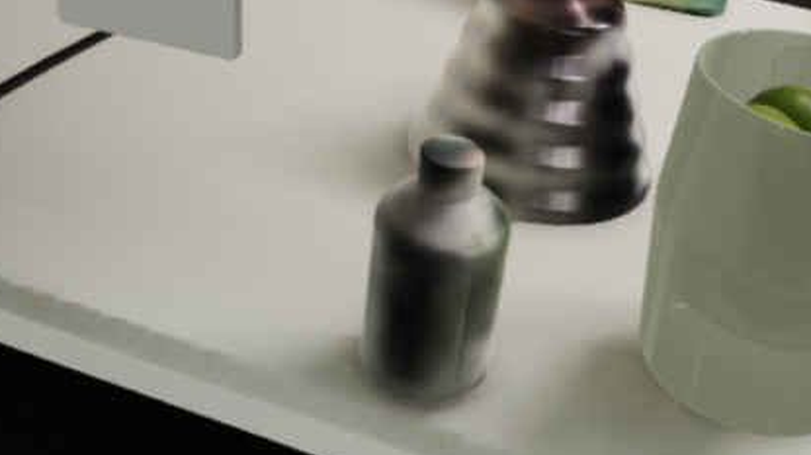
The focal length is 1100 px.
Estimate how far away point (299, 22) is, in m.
0.838
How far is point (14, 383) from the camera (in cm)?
54.4
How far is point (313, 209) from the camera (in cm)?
61.3
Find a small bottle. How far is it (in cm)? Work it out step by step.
Position in the image: (446, 346)
Edges: (413, 399), (457, 137)
Size in pixels = sqrt((457 - 413)^2 + (399 - 137)^2) = 266 px
True size ≈ 11.9 cm
Depth = focal length * true size / size in pixels = 1100 * 11.9 / 266 = 49.2 cm
